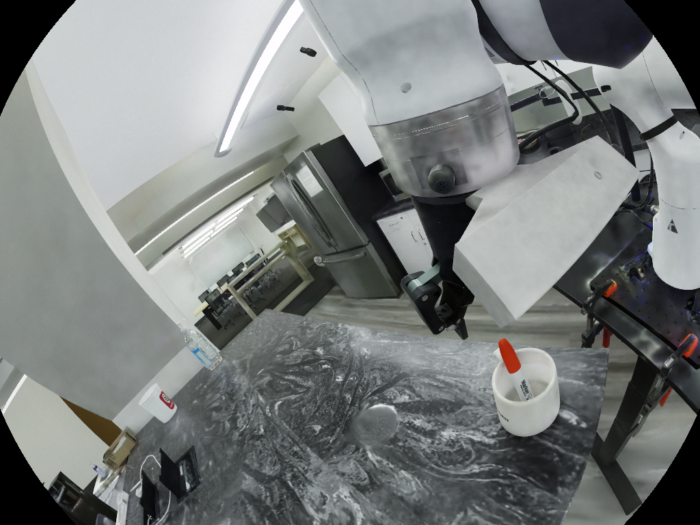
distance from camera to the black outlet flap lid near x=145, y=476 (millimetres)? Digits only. 490
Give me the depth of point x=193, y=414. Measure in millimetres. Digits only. 849
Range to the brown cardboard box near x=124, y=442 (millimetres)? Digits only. 781
